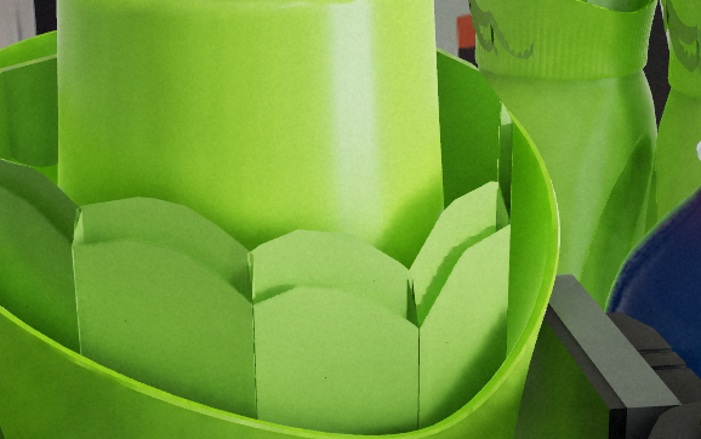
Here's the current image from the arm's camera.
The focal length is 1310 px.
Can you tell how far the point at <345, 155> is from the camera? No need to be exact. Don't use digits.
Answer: Eleven centimetres.
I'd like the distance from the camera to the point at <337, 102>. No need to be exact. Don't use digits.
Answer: Eleven centimetres.
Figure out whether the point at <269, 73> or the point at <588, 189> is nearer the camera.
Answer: The point at <269, 73>.
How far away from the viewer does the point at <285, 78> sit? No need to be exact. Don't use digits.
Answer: Eleven centimetres.
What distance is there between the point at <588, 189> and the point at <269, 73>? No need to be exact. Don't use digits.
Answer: Thirty centimetres.
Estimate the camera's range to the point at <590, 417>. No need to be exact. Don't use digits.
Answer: Twelve centimetres.
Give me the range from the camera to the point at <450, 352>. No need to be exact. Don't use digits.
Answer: Twelve centimetres.
